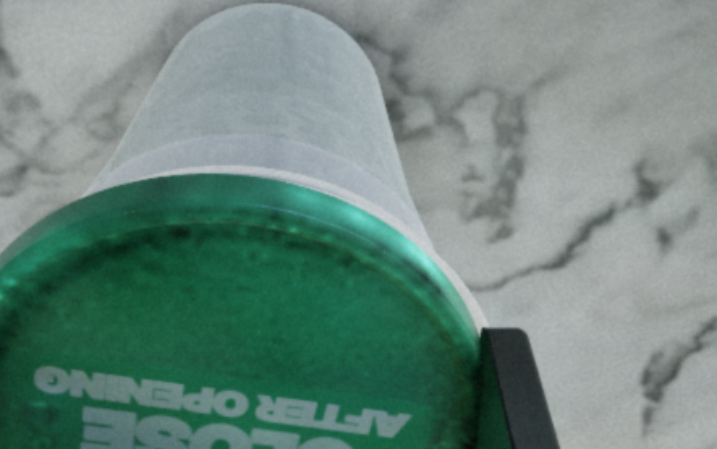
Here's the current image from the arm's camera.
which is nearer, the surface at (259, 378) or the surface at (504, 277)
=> The surface at (259, 378).
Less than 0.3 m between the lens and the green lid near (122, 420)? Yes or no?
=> Yes.
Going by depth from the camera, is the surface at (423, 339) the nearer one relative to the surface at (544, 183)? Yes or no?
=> Yes.
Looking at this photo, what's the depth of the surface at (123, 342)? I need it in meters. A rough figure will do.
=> 0.14 m.
